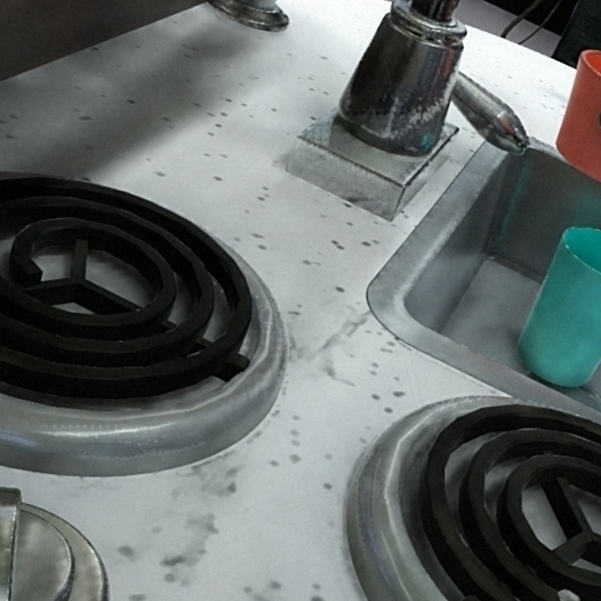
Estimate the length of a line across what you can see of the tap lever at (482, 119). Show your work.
True span ≈ 1.9 cm
Endpoints: (473, 129), (501, 101)
Apparent span = sqrt((501 - 473)^2 + (129 - 101)^2) = 40 px
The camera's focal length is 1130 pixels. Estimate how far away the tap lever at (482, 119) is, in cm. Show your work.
Depth = focal length * true span / apparent span = 1130 * 1.9 / 40 = 53.7 cm
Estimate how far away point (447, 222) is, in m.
0.493
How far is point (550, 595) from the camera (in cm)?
29.0
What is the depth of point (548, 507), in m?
0.341
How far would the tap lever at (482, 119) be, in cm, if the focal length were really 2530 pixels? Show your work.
Depth = focal length * true span / apparent span = 2530 * 1.9 / 40 = 120.2 cm
